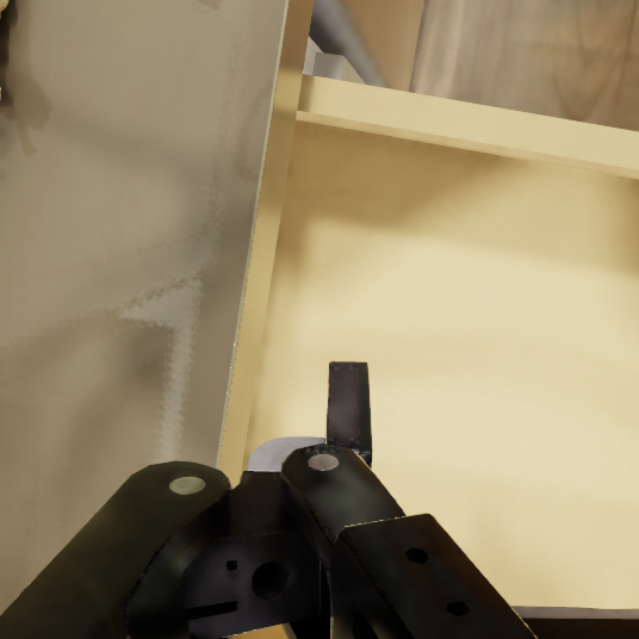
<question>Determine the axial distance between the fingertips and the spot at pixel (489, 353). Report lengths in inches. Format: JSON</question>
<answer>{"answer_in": 8.5}</answer>
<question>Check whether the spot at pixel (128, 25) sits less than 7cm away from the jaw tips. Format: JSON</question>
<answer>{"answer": false}</answer>
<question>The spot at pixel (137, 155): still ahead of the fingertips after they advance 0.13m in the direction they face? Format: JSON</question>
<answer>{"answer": false}</answer>
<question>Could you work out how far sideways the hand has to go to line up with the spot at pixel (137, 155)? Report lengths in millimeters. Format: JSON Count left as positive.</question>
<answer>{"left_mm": 85}</answer>
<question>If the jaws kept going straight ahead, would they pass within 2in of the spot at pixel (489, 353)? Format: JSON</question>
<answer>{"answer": false}</answer>
